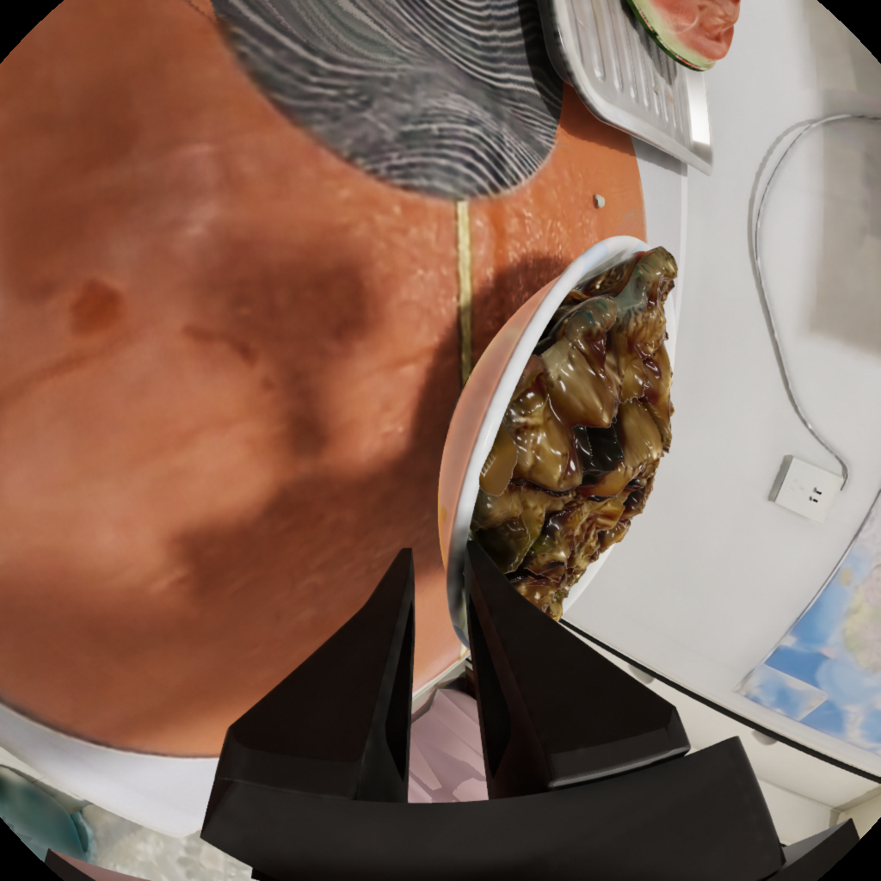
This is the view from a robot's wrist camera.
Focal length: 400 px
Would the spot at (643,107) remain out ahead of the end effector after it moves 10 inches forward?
no

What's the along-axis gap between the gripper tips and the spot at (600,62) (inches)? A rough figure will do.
Depth-wise, along the approach, the spot at (600,62) lies in front of the fingers by 6 inches.

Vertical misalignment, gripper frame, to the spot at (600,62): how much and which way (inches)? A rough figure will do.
To bring the jaws onto the spot at (600,62) vertically in the wrist view, the gripper should travel 8 inches up.

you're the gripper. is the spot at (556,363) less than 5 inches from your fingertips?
yes

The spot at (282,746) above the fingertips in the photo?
No.

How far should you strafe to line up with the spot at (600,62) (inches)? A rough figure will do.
Measured sideways from the fingers, the position of the spot at (600,62) is 4 inches right.

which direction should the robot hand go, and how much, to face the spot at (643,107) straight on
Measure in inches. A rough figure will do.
To face the spot at (643,107) head-on, the hand should translate 6 inches right and 8 inches up.

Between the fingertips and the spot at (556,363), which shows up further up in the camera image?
In the camera image, the spot at (556,363) appears further up.

